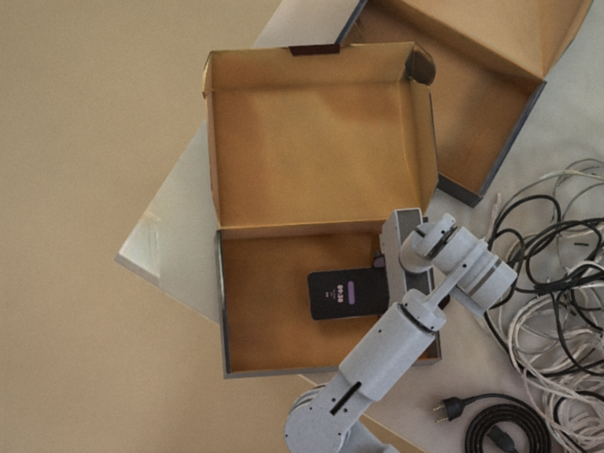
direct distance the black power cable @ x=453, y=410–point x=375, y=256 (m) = 0.28
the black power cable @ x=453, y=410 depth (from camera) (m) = 2.39
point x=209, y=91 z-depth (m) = 2.40
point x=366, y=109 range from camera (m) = 2.43
